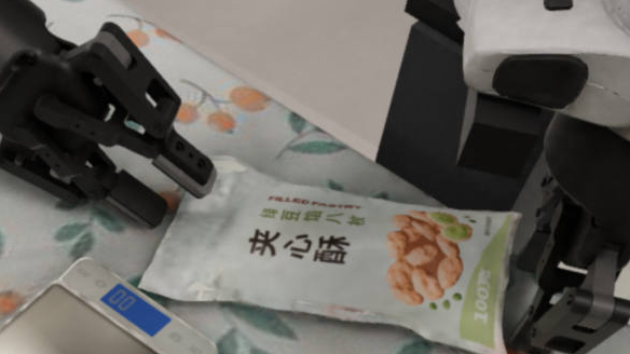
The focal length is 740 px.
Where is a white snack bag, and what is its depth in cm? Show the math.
Position in the image: (447, 286)
Opposite edges: (176, 214), (504, 294)
Size in the image = √((504 − 176)² + (294 − 214)²) = 338 px
Physical size ≈ 20.1 cm
Distance = focal length × physical size / size in the image = 740 × 20.1 / 338 = 44.0 cm
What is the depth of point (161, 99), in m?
0.40
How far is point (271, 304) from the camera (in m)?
0.43
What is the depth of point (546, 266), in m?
0.37
